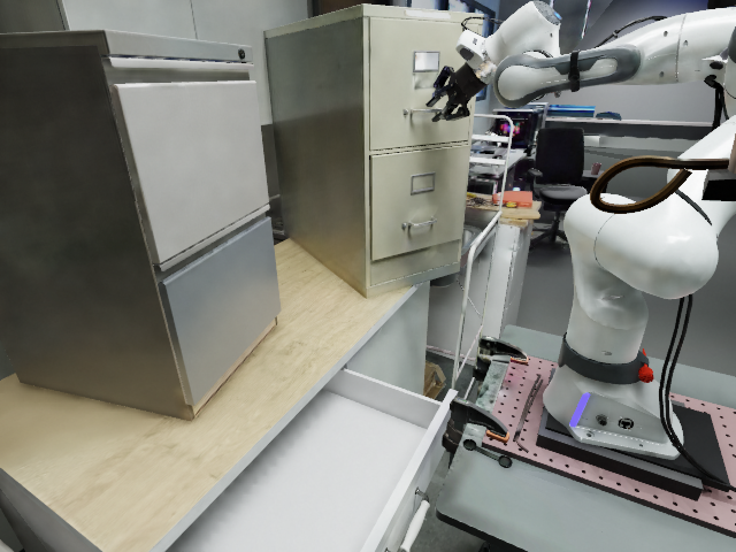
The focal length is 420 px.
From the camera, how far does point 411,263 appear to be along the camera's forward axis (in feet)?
4.384

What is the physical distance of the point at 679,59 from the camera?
2.325ft

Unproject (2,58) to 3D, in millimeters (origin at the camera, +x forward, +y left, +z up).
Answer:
(604, 525, 313)

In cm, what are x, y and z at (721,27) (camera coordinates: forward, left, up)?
(66.5, -56.0, 39.4)

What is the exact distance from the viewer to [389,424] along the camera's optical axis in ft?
3.347

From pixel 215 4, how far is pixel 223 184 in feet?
2.752

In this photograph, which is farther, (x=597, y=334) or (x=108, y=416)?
(x=108, y=416)

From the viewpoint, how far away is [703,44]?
68.1cm

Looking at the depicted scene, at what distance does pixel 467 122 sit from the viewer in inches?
49.05

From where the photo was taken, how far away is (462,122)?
1.237 meters

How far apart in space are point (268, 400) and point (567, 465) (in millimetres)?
582

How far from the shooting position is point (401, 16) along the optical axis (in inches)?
40.19

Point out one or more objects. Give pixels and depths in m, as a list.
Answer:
- orange case (527, 199): 2.218 m
- white rack (483, 139): 1.847 m

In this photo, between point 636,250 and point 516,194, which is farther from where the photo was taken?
point 516,194

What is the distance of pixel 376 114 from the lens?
108.2cm

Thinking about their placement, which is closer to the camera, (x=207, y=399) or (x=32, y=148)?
(x=32, y=148)

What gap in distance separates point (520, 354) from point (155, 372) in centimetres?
76.6

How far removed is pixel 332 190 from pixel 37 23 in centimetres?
82.4
